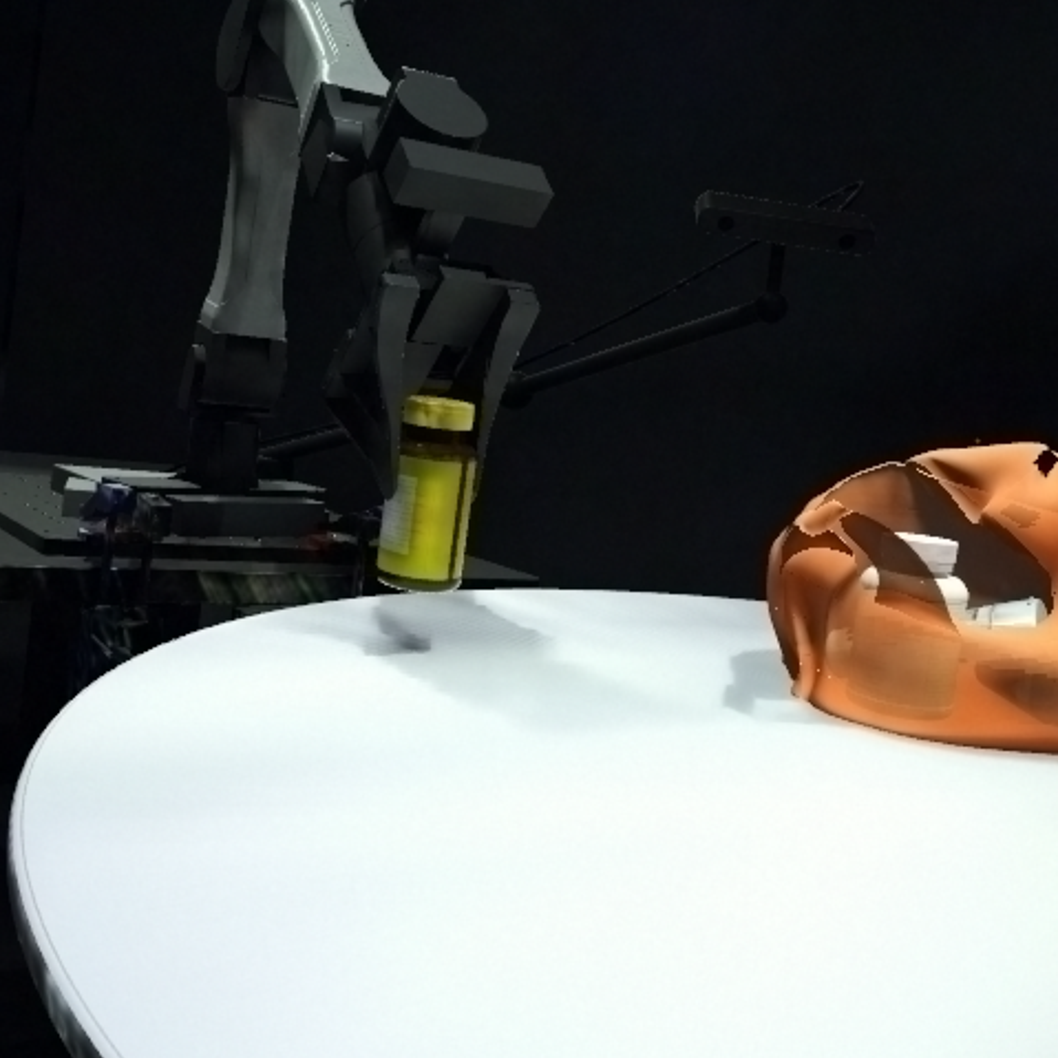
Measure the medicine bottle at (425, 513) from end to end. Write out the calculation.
Physical size ≈ 9.2 cm
Edge pixels: (416, 591), (436, 428)
Size in pixels = sqrt((436 - 416)^2 + (591 - 428)^2) = 164 px
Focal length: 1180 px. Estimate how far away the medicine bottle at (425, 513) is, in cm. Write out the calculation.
Distance = focal length * physical size / size in pixels = 1180 * 9.2 / 164 = 66.2 cm
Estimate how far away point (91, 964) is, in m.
0.30
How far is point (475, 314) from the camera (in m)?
0.68
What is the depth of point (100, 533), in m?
0.88
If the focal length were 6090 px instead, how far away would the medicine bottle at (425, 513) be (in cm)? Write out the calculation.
Distance = focal length * physical size / size in pixels = 6090 * 9.2 / 164 = 341.6 cm
